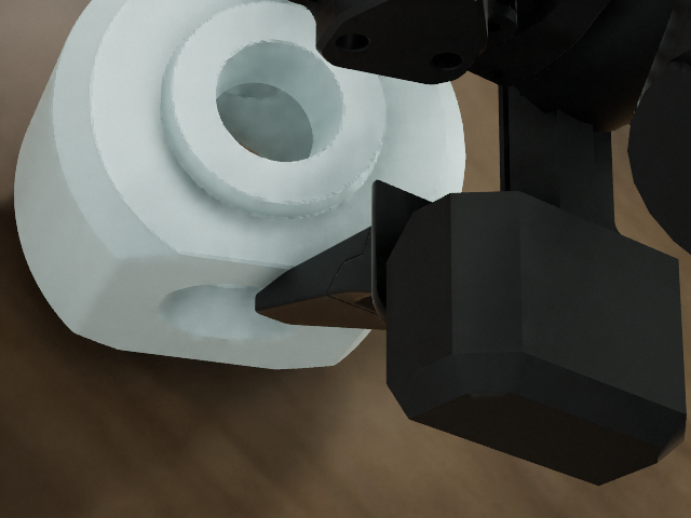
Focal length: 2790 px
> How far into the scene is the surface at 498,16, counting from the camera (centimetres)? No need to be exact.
51 centimetres
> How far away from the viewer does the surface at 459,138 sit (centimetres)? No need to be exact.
63 centimetres
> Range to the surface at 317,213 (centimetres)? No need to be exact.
60 centimetres
